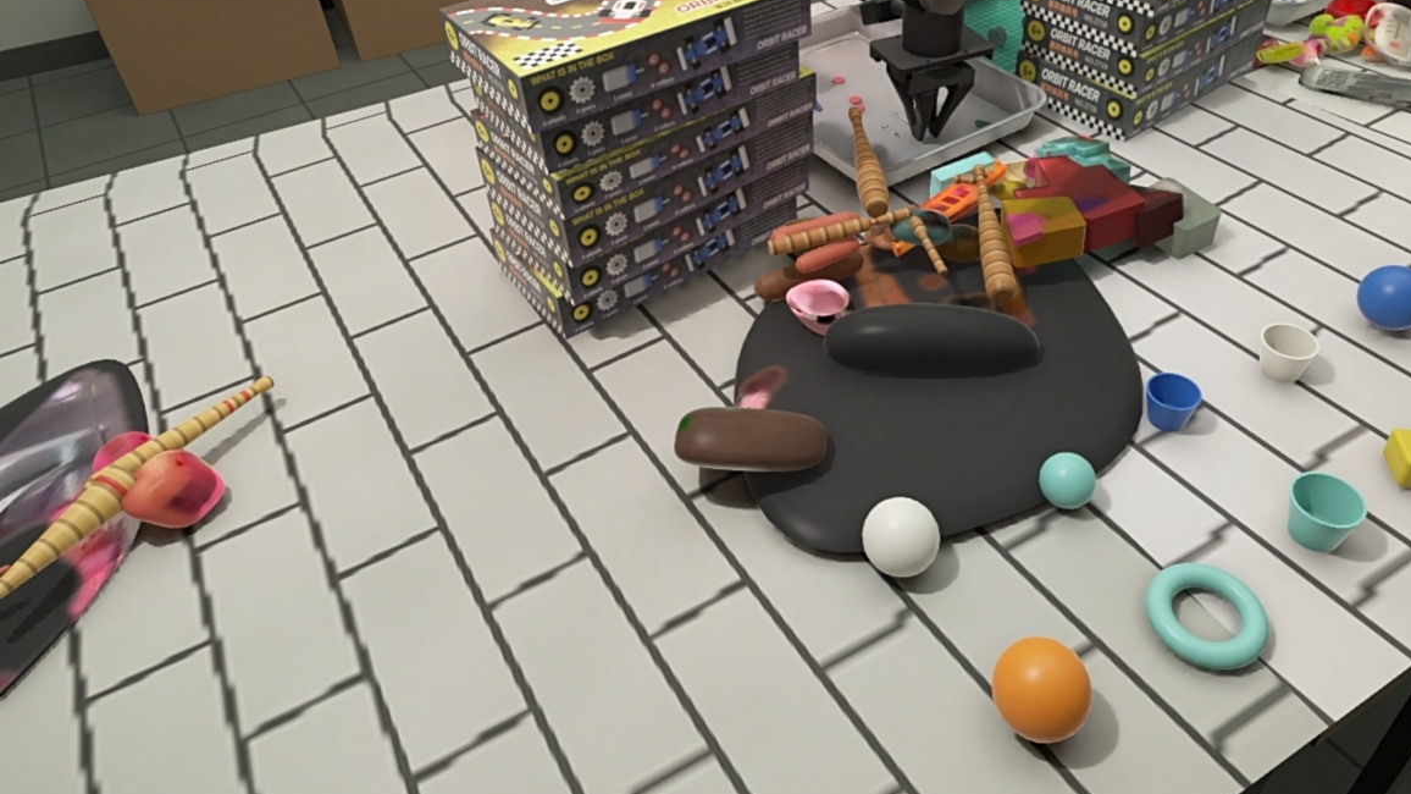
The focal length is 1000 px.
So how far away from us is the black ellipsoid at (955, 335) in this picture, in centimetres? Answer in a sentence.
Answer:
Looking through the camera, the black ellipsoid at (955, 335) is about 68.9 centimeters away.
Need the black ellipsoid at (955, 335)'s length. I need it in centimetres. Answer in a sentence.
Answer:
At its longest, the black ellipsoid at (955, 335) measures roughly 15.2 centimeters.
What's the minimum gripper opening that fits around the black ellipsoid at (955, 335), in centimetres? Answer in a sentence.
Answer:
The span of the black ellipsoid at (955, 335) from edge to edge is 5.0 centimeters.
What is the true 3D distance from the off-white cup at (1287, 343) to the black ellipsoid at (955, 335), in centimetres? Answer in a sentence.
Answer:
The distance from the off-white cup at (1287, 343) to the black ellipsoid at (955, 335) is 25.0 centimeters.
